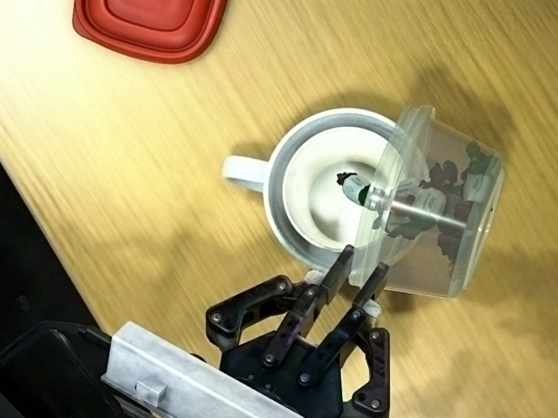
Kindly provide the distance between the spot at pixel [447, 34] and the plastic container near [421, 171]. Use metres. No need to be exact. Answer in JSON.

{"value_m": 0.3}

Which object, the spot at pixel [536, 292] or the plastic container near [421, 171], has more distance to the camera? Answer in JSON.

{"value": "spot at pixel [536, 292]"}

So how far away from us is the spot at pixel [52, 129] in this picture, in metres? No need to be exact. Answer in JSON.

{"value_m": 1.5}

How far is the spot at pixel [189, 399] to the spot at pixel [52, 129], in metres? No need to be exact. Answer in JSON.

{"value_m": 0.4}

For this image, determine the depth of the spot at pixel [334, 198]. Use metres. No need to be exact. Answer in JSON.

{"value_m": 1.5}

